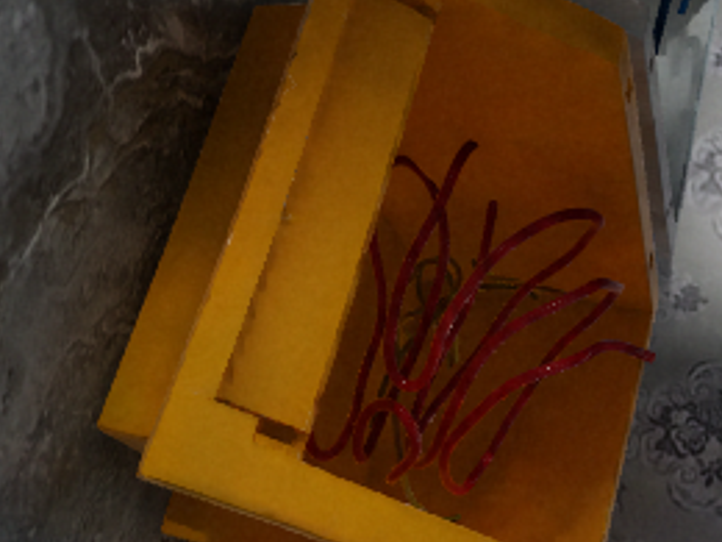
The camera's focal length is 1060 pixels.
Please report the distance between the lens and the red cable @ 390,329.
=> About 25.2 centimetres
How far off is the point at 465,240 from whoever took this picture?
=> About 32.3 centimetres
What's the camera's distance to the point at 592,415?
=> About 32.4 centimetres
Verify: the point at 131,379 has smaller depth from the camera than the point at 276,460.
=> Nope
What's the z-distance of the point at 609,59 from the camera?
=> About 22.2 centimetres
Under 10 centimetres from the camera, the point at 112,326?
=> Nope
